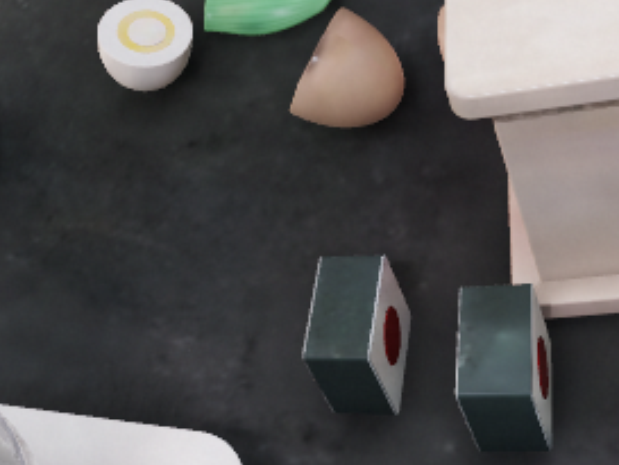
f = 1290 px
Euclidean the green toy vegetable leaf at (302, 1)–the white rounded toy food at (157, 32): 0.061 m
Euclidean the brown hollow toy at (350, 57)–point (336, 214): 0.056 m
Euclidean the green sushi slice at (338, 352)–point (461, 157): 0.108 m
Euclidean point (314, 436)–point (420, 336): 0.047 m
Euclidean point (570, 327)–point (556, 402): 0.026 m
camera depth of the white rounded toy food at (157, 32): 0.508 m
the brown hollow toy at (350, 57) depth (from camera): 0.453 m
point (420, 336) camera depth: 0.424 m
